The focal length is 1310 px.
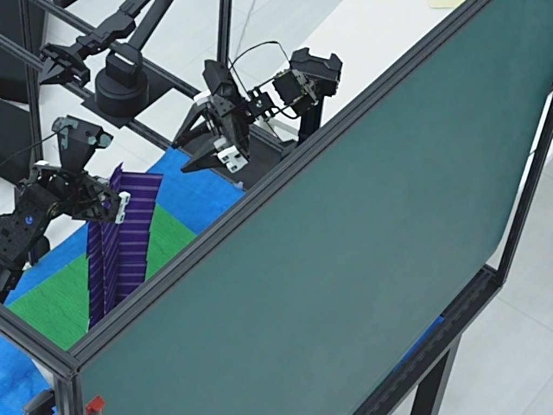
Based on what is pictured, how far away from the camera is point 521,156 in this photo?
93.94 inches

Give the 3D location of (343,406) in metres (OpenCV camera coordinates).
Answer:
(0.116, 0.345, 2.277)

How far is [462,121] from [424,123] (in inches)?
6.18

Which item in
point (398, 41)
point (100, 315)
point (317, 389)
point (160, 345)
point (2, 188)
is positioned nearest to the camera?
point (160, 345)

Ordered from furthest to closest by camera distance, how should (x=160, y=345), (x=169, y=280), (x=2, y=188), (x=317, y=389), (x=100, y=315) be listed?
(x=2, y=188) → (x=100, y=315) → (x=317, y=389) → (x=160, y=345) → (x=169, y=280)

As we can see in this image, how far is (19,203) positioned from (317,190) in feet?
1.501

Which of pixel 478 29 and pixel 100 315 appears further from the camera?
pixel 100 315

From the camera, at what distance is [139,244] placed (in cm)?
226.4

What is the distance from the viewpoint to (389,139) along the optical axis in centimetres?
175.8

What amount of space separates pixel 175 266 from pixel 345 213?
1.444ft

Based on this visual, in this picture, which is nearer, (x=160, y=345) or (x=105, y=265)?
(x=160, y=345)

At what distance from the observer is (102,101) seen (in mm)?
2895

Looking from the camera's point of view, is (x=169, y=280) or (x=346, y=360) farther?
(x=346, y=360)

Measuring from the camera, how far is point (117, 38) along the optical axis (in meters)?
2.772

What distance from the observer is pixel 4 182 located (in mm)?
3774

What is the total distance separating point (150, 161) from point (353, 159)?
2.239m

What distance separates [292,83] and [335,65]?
1.083 feet

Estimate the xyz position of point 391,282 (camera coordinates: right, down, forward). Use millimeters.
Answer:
(187, 121, 2125)

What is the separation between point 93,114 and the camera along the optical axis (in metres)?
3.982

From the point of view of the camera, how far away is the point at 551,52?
2187 millimetres

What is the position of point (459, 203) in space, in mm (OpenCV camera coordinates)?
(309, -7, 2206)

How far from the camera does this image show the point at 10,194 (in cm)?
374.6

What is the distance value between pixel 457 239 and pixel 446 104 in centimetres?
48.9
